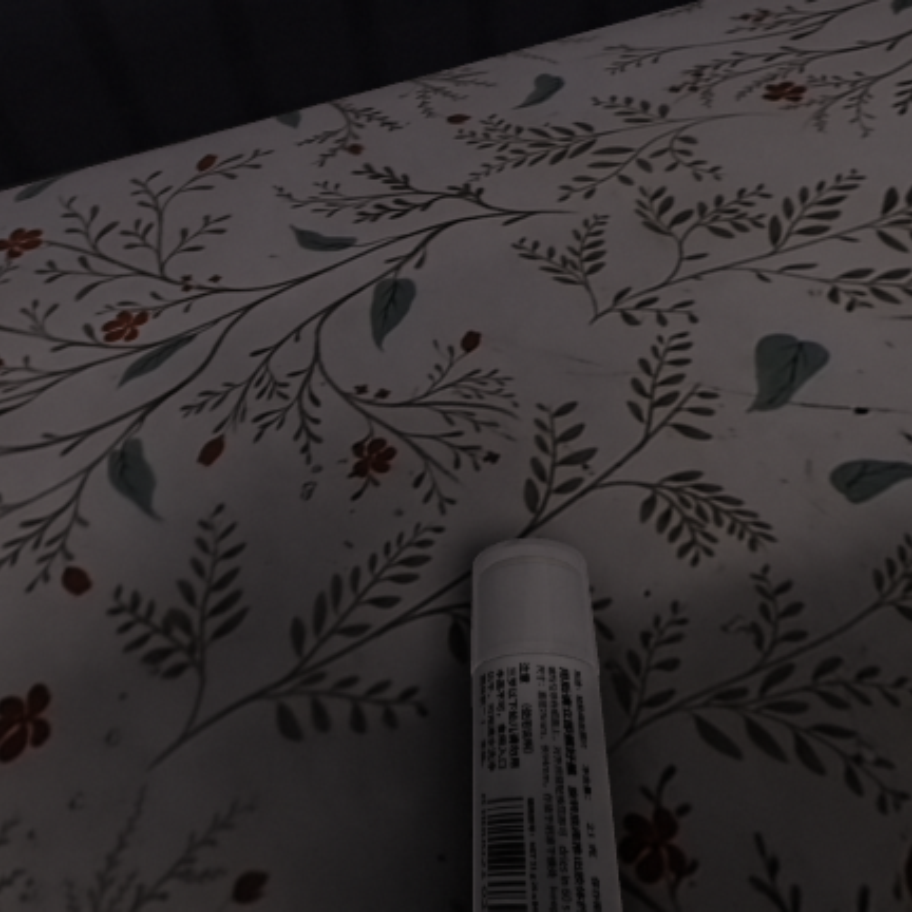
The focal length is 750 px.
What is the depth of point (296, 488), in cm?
20.5
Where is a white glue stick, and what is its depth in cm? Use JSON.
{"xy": [554, 866], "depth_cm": 12.2}
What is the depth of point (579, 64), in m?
0.315
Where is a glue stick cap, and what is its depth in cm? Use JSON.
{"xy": [514, 613], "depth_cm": 14.9}
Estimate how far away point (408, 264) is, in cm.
25.4
